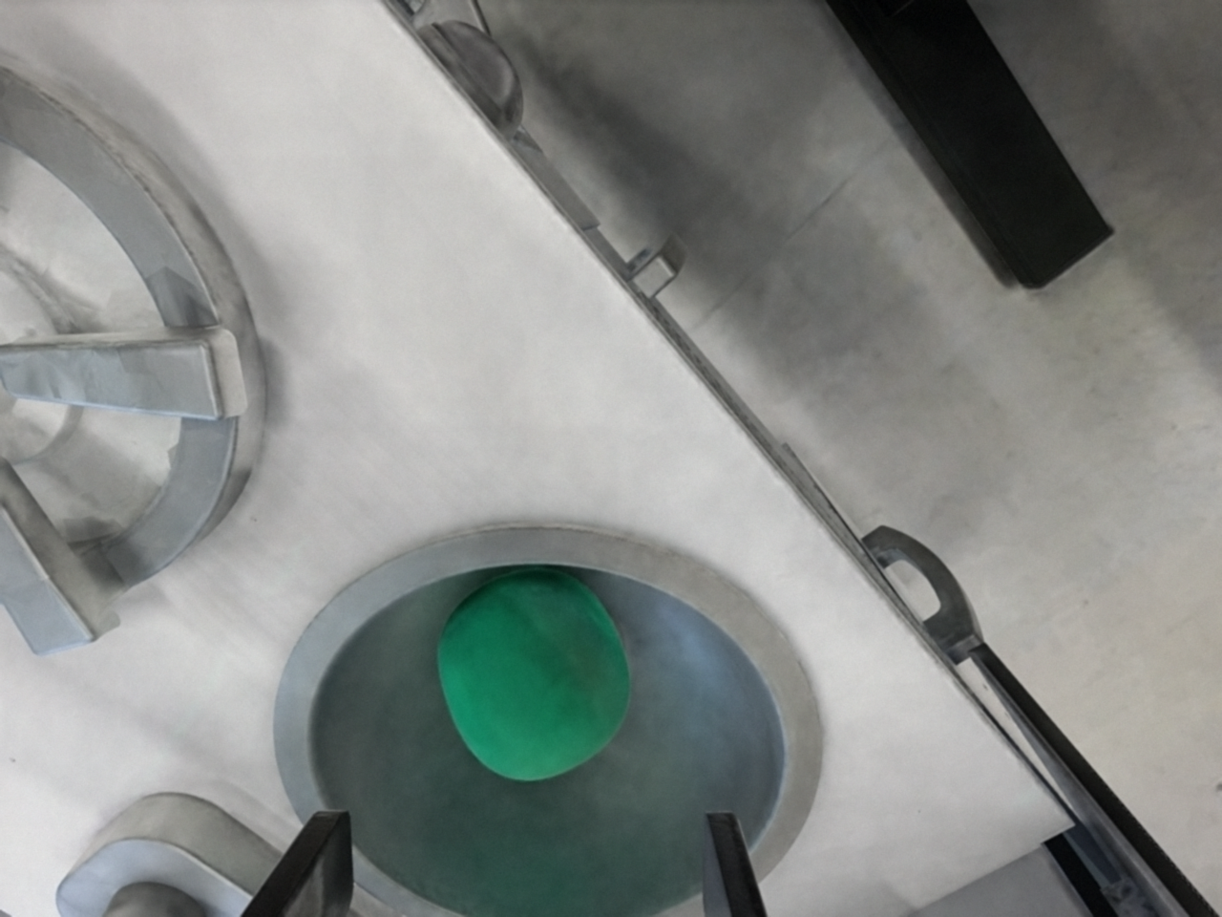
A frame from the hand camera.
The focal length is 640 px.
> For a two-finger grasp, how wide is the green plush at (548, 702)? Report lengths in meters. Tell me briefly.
My estimate is 0.059 m.
